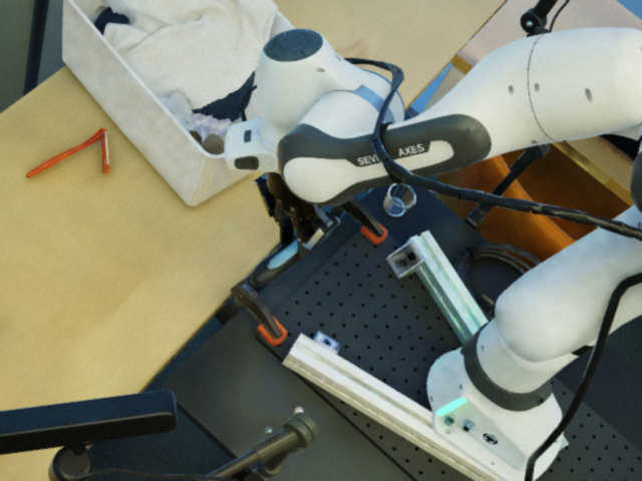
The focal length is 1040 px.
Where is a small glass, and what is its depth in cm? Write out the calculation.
Pixel: (406, 198)
Edge pixels: (385, 211), (410, 186)
Span in pixels = √((410 - 385)² + (211 - 186)²) = 35 px
Actual span ≈ 5.8 cm
Depth = focal length × actual span / span in pixels = 1040 × 5.8 / 35 = 172.3 cm
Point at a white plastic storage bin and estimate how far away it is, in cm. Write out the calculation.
Pixel: (127, 96)
Edge pixels: (63, 11), (222, 190)
Span in pixels = √((222 - 63)² + (190 - 11)²) = 239 px
Actual span ≈ 37.0 cm
Depth = focal length × actual span / span in pixels = 1040 × 37.0 / 239 = 161.0 cm
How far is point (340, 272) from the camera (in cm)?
164.2
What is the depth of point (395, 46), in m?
1.976
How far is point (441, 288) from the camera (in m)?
1.641
